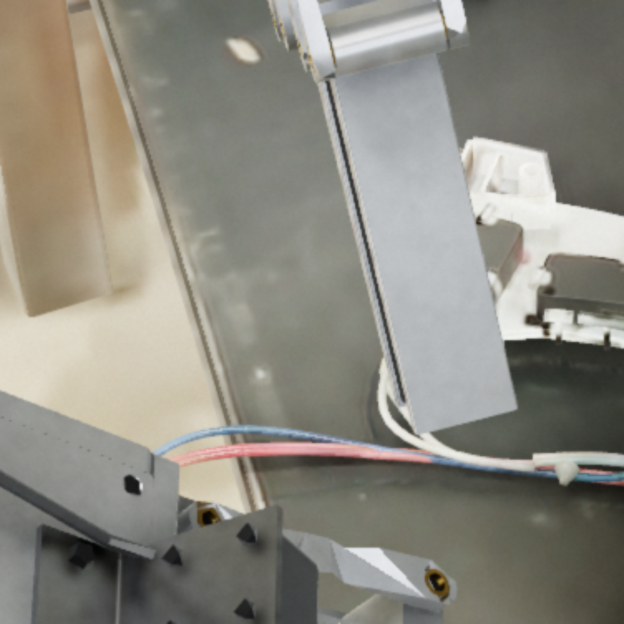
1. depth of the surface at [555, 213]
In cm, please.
103.4 cm
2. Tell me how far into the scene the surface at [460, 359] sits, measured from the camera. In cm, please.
83.6 cm
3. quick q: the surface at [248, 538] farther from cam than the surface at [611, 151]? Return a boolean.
False
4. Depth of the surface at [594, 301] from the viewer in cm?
100.6 cm
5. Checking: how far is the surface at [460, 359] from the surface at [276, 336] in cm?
21.0 cm
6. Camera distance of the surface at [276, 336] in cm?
104.1 cm
